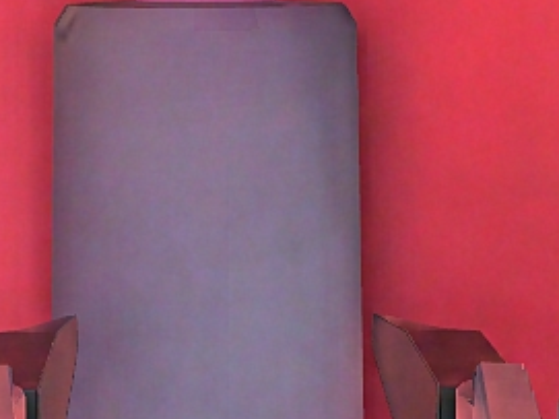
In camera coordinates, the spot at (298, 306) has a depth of 0.24 m.
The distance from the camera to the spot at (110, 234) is 0.24 m.
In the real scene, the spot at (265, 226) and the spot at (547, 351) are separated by 0.06 m, point to point.
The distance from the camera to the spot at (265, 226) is 0.24 m.
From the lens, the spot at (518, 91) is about 0.23 m away.
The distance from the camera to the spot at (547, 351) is 0.23 m.
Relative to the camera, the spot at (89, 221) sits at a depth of 0.24 m.
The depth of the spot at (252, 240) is 0.24 m.
